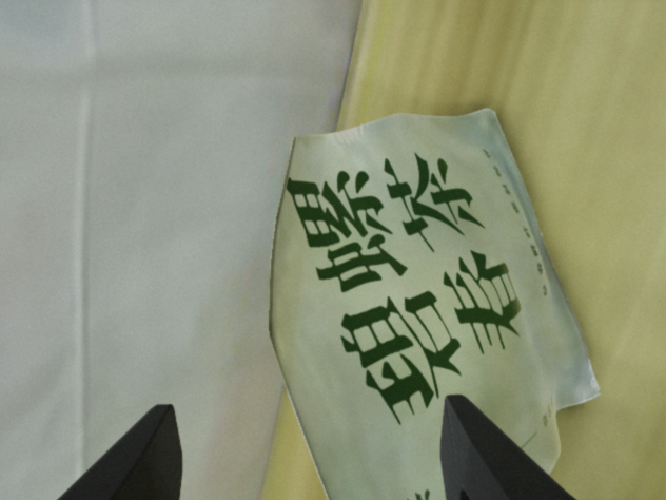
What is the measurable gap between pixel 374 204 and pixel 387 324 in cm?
5.0

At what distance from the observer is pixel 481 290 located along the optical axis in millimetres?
258

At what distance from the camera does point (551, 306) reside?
313 millimetres

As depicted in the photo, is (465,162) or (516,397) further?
(465,162)

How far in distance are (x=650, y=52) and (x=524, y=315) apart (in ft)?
0.438

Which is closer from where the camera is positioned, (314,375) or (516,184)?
(314,375)

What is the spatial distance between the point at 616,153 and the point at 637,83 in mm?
32

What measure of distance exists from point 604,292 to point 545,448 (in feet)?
0.304

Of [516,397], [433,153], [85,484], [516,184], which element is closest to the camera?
[85,484]

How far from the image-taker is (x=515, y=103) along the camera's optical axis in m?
0.325

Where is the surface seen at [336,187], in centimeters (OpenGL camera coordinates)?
(0.1, 2.3, -23.1)

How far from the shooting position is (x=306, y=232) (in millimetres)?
211

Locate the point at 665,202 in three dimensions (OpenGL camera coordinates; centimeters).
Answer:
(15.5, 2.2, -29.9)

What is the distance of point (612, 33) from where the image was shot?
29.8 cm

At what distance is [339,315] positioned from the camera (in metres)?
0.207

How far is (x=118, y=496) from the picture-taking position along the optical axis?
7.7cm

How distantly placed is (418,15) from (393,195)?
0.140 meters

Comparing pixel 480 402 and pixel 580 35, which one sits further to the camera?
pixel 580 35

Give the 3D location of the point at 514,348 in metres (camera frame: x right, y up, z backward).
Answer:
(0.073, -0.039, -0.257)

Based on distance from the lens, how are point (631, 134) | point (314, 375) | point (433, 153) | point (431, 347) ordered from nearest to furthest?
point (314, 375)
point (431, 347)
point (433, 153)
point (631, 134)

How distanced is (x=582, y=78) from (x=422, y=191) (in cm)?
11.3

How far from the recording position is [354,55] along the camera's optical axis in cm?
36.5

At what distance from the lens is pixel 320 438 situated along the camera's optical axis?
0.603ft
